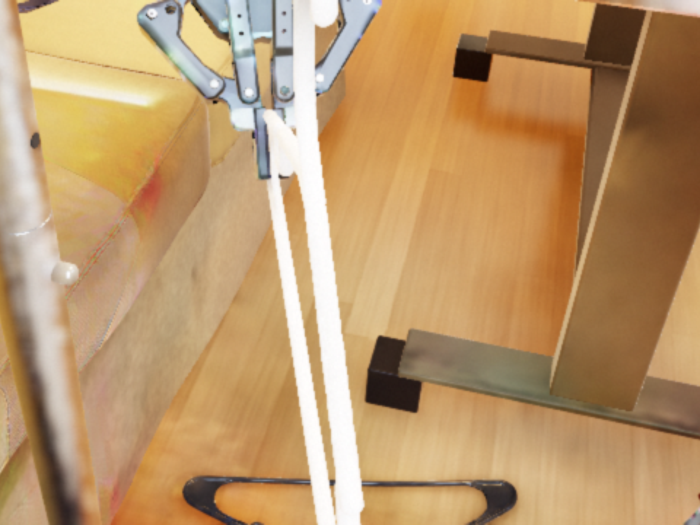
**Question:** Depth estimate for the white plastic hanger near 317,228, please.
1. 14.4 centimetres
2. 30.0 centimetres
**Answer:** 2

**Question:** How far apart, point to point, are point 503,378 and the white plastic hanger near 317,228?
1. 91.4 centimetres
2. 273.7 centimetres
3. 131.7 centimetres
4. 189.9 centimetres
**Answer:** 1

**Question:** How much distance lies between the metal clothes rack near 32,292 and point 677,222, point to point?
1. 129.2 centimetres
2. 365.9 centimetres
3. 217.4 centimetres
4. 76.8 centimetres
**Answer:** 4

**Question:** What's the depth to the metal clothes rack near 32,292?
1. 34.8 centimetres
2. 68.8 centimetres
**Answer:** 1

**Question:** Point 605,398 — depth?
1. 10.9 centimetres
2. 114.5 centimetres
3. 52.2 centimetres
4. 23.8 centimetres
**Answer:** 2

